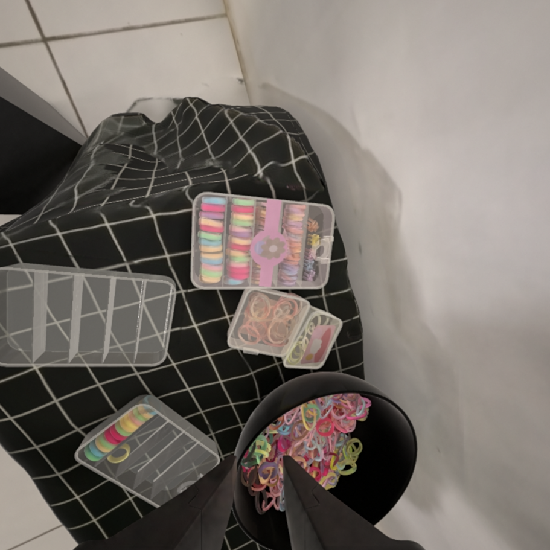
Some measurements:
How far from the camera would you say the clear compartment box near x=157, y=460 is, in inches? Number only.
9.9

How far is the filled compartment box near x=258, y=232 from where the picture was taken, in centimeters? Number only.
20.3

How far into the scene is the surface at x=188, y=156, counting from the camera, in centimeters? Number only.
28.6

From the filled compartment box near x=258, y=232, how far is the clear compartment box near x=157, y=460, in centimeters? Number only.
25.6

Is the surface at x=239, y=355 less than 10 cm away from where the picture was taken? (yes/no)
No

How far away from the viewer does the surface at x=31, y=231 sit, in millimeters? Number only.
177

